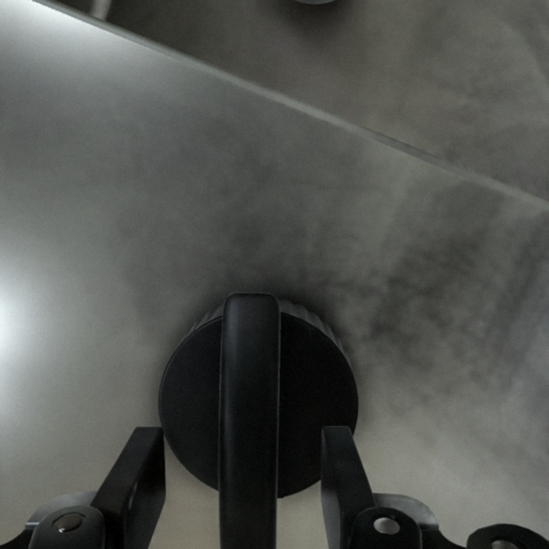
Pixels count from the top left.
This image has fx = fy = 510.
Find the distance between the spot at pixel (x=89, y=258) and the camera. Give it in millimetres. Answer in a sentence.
From the viewpoint of this photo, the spot at pixel (x=89, y=258) is 186 mm away.
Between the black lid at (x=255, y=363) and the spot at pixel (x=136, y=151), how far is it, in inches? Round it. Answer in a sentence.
The Euclidean distance from the spot at pixel (x=136, y=151) to the black lid at (x=255, y=363) measures 4 in.
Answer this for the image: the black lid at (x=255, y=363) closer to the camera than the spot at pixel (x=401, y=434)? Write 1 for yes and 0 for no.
1
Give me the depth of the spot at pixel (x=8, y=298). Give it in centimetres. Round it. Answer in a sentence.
Relative to the camera, the spot at pixel (x=8, y=298) sits at a depth of 19 cm.
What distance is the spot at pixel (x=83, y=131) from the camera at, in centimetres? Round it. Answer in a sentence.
Relative to the camera, the spot at pixel (x=83, y=131) sits at a depth of 18 cm.
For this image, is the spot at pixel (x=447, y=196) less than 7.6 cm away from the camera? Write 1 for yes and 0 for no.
0
